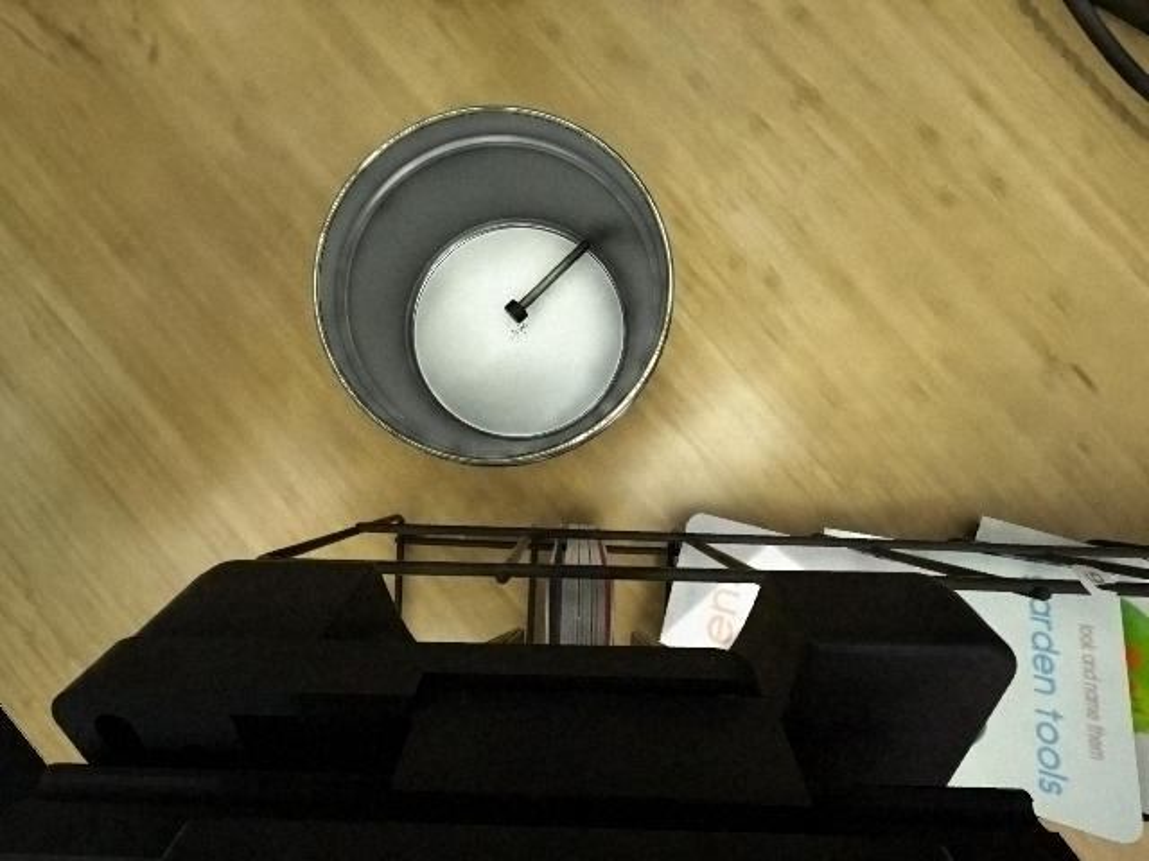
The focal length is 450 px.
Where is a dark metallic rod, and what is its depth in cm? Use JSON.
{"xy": [516, 309], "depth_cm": 19.0}
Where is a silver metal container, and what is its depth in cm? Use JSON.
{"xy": [442, 269], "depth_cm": 20.1}
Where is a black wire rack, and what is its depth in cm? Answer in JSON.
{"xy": [957, 580], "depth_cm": 11.2}
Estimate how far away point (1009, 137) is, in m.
0.226
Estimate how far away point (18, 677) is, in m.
0.223
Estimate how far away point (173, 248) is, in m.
0.229
